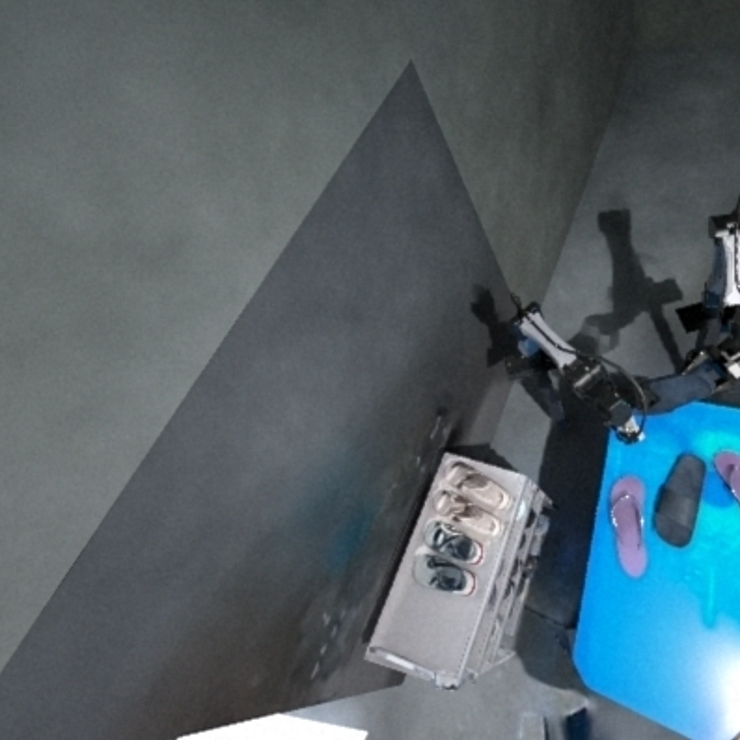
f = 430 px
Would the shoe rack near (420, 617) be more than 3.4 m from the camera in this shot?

no

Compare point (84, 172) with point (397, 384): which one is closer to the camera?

point (84, 172)

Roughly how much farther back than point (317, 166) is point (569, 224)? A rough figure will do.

approx. 1.5 m

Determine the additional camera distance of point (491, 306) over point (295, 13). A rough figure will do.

approx. 1.0 m

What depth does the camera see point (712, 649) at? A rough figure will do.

approx. 1.0 m

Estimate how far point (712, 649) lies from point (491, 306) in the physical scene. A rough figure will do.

approx. 1.3 m

